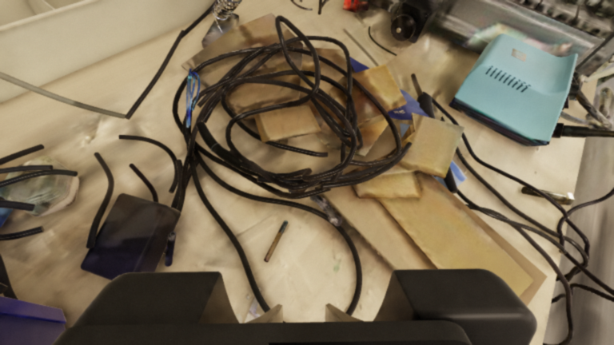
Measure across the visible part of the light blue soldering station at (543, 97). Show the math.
True size ≈ 13.4 cm
Endpoints: (518, 143), (566, 56)
Size in pixels = √((566 − 518)² + (143 − 56)²) = 99 px
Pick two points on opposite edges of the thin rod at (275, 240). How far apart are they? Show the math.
True size ≈ 4.7 cm
Endpoints: (265, 261), (286, 220)
Size in pixels = √((286 − 265)² + (261 − 220)²) = 46 px
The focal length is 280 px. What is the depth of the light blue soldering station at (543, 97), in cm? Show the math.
Distance from the camera = focal length × true size ÷ size in pixels = 280 × 13.4 ÷ 99 = 37.9 cm
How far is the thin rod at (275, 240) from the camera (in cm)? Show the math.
Distance from the camera = focal length × true size ÷ size in pixels = 280 × 4.7 ÷ 46 = 28.6 cm
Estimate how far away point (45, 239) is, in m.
0.26
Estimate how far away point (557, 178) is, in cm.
38.1
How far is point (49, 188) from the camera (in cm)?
25.9
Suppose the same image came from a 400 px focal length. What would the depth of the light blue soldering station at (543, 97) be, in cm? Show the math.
Distance from the camera = focal length × true size ÷ size in pixels = 400 × 13.4 ÷ 99 = 54.1 cm
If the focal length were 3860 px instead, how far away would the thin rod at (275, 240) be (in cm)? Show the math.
Distance from the camera = focal length × true size ÷ size in pixels = 3860 × 4.7 ÷ 46 = 394.4 cm
